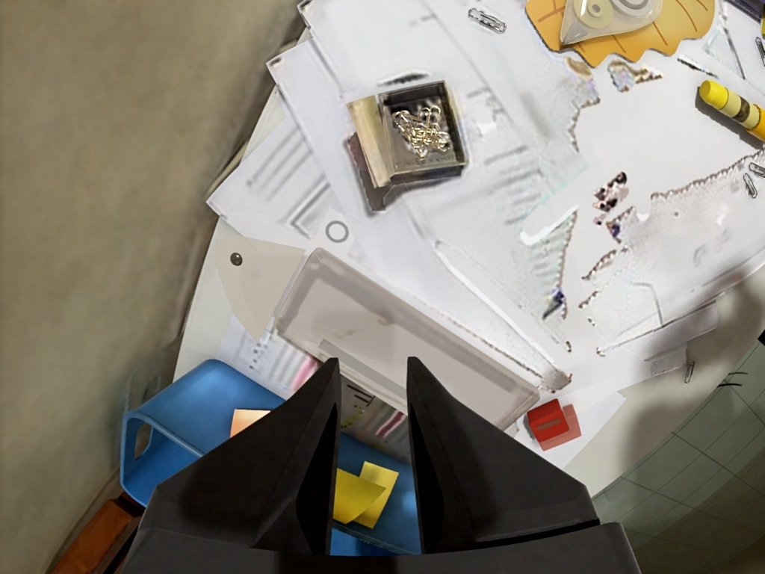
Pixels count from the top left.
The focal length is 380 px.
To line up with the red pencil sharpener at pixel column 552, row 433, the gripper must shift right.
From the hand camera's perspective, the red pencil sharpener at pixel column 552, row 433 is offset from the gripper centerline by 5.7 inches down.
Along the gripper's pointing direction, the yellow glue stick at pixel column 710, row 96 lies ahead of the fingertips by 3.5 inches.
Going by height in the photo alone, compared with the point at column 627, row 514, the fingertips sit higher.
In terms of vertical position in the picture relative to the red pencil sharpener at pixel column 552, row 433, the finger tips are further up.
